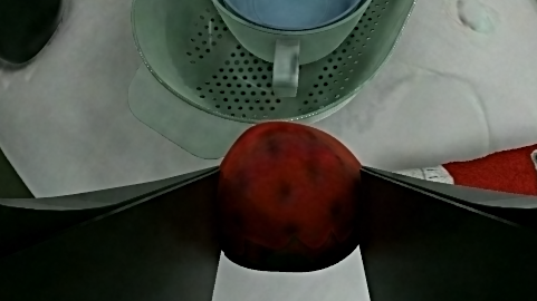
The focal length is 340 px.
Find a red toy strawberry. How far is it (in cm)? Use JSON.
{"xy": [293, 185], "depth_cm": 7.7}
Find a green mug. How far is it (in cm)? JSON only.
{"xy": [281, 47], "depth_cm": 21.0}
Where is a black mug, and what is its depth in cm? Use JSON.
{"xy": [19, 0], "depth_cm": 23.2}
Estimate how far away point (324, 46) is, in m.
0.237
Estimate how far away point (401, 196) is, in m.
0.058
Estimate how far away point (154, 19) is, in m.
0.228
